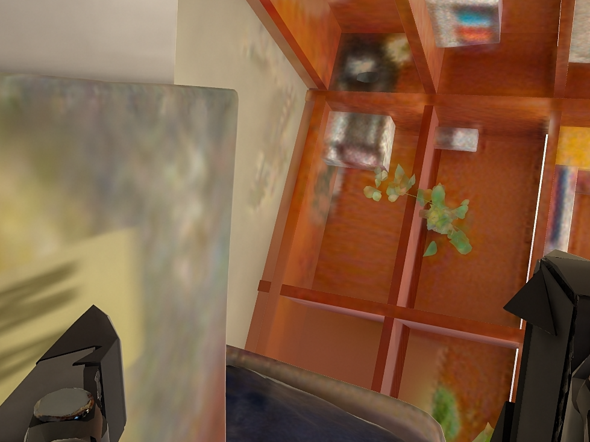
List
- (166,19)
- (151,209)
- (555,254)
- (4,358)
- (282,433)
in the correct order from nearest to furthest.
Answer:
(555,254) < (4,358) < (151,209) < (166,19) < (282,433)

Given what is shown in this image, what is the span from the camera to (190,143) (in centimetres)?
20.1

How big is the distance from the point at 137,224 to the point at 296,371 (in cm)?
67.0

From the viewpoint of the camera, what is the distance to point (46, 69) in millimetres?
166

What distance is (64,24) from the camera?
0.170 meters

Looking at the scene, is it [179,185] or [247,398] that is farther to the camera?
[247,398]

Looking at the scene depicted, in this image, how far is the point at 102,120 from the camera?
161 mm

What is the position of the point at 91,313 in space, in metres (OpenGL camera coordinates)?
(-0.044, -0.020, -0.126)

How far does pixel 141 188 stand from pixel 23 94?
5.0 cm

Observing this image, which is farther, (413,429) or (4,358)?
(413,429)

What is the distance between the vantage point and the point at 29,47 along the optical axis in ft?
0.526

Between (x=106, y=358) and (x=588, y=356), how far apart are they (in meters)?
0.083

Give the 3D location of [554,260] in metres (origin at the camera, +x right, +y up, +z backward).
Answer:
(0.048, -0.007, -0.108)

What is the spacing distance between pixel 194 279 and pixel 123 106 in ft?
0.249

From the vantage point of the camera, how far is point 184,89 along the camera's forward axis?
7.61 inches

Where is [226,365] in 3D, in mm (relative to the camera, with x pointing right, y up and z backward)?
(-95, -201, -814)

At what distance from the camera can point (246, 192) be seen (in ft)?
6.636

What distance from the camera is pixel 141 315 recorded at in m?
0.192

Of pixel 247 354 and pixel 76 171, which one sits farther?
pixel 247 354

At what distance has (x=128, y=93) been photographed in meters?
0.169

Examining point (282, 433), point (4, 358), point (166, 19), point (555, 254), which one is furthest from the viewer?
point (282, 433)

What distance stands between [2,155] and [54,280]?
3.7 cm

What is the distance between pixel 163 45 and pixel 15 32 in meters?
0.062
